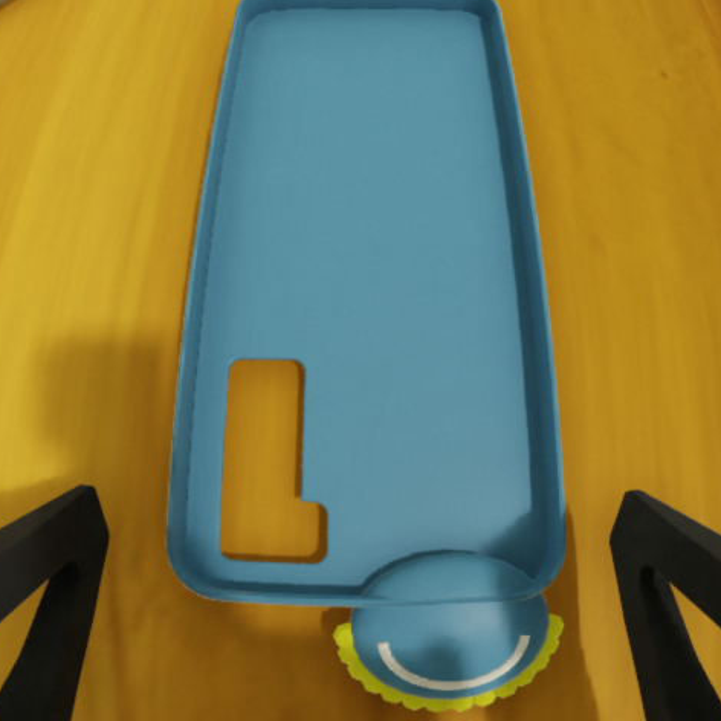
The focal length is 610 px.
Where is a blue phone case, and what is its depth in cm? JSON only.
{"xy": [391, 87], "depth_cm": 16.3}
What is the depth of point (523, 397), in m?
0.129
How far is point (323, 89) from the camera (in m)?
0.163
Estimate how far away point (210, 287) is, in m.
0.139
